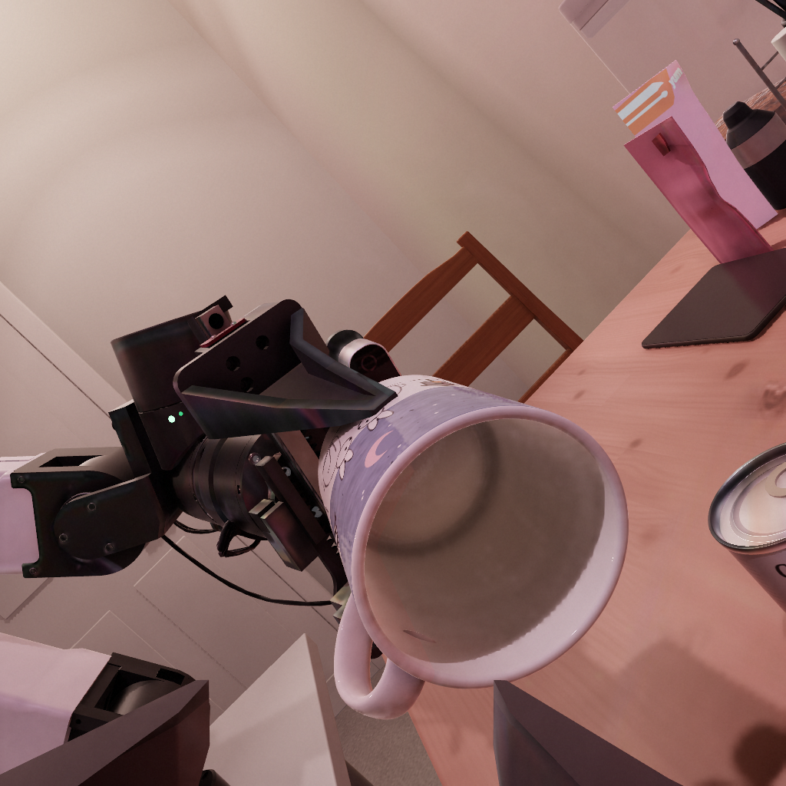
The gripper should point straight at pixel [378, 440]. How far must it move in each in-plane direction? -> 0.002 metres to the right / 0.032 metres up
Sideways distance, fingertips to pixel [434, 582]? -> 0.021 metres to the right
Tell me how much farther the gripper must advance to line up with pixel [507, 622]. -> 0.108 metres
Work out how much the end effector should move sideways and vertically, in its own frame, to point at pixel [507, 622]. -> 0.042 metres to the right / 0.027 metres down
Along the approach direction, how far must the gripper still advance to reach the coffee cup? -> 0.134 metres
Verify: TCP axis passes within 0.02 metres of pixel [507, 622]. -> no
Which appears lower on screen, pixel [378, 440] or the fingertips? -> the fingertips
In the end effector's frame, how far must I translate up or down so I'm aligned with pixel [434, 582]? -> 0.023 metres down
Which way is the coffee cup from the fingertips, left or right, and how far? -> 0.048 metres to the right
